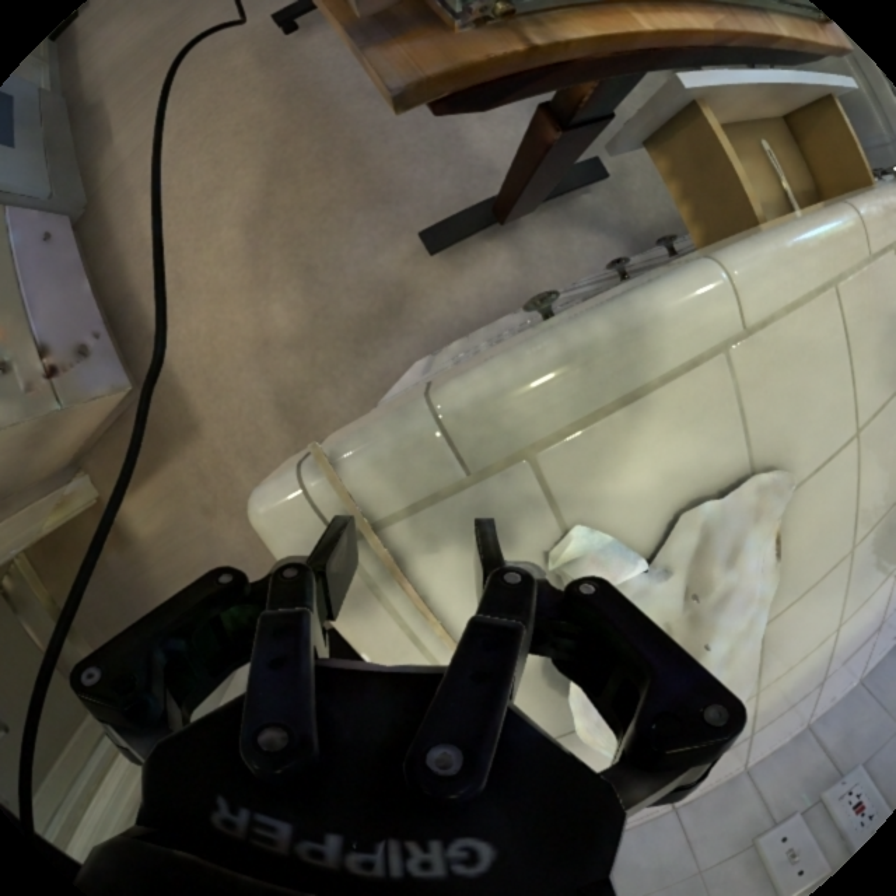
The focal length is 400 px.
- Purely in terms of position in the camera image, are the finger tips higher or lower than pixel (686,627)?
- higher
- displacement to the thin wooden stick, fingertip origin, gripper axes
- left by 0.4 cm, down by 4.8 cm, forward by 2.5 cm
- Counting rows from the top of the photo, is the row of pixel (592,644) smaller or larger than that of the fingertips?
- larger
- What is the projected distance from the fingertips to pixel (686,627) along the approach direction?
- 0.8 cm
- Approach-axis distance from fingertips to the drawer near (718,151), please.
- 12.9 cm
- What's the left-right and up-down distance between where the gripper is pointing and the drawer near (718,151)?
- right by 23.2 cm, up by 24.7 cm
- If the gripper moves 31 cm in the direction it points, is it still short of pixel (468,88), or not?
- no
